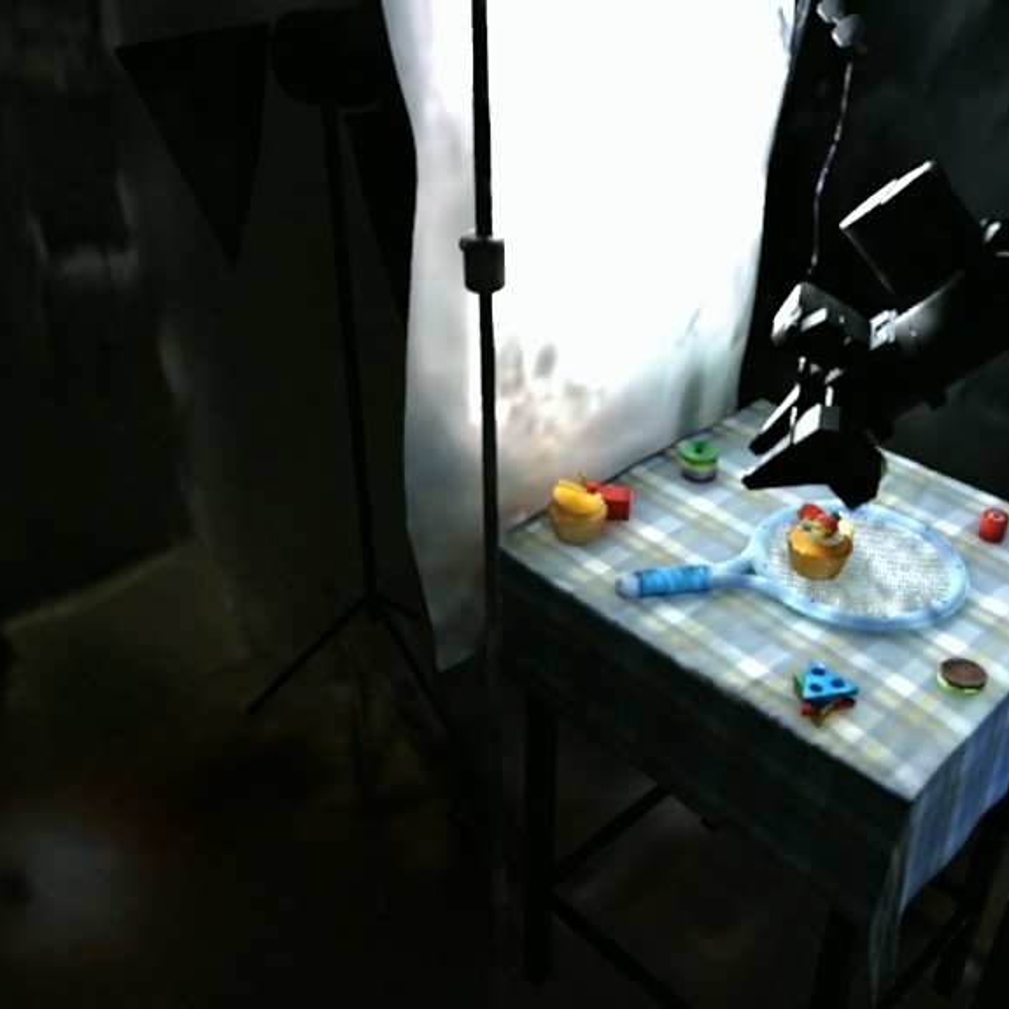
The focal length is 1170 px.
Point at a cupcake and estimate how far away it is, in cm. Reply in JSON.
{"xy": [810, 540], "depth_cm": 122.1}
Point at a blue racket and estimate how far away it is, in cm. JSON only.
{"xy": [729, 577], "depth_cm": 122.6}
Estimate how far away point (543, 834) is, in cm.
154.4
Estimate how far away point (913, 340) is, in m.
0.753
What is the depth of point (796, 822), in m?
1.101
